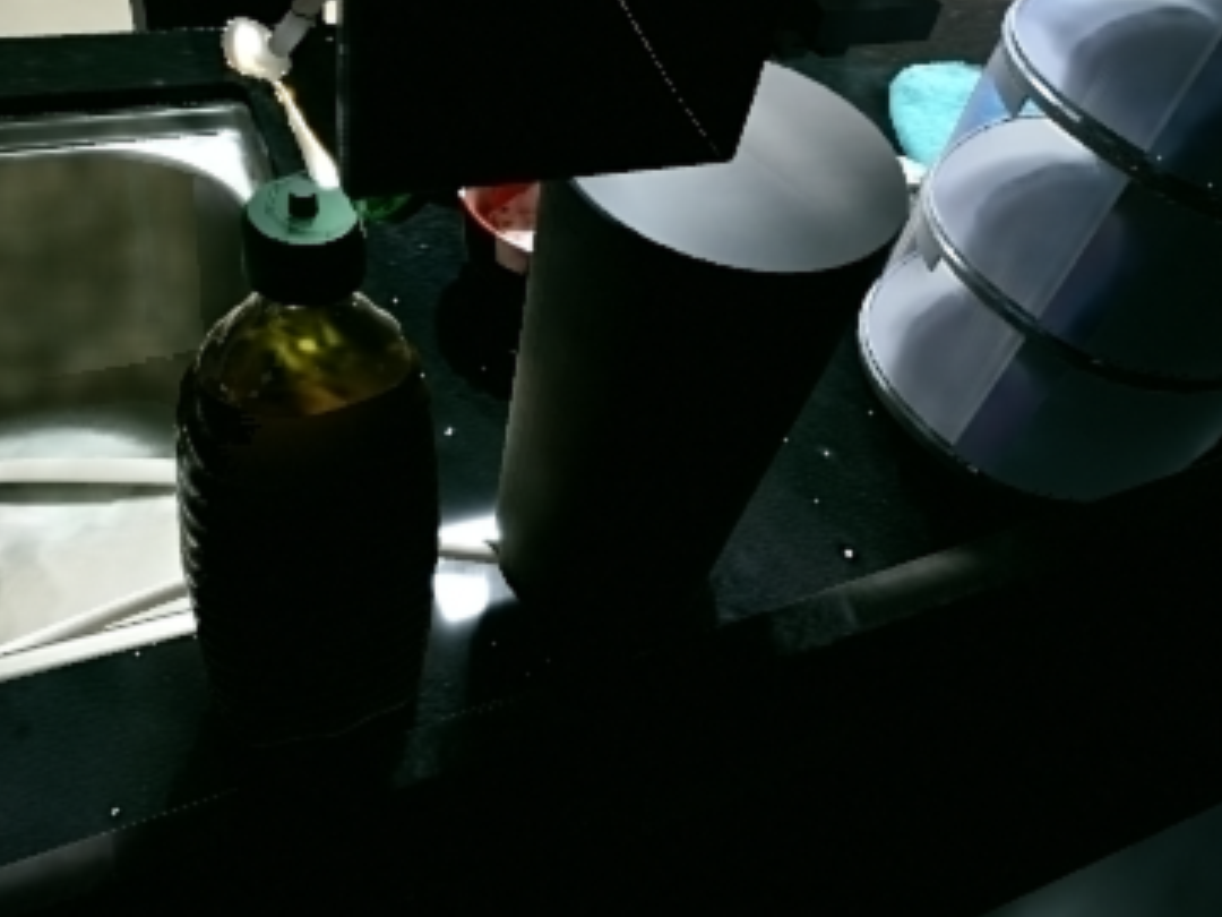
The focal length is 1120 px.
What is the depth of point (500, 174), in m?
0.220
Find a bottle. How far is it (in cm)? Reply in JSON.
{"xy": [276, 480], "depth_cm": 33.7}
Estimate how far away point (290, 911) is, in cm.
38.6
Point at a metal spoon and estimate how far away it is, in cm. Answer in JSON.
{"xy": [242, 42], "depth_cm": 78.9}
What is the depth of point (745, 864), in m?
0.785
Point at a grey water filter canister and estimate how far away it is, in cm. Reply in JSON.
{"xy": [602, 511], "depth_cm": 46.0}
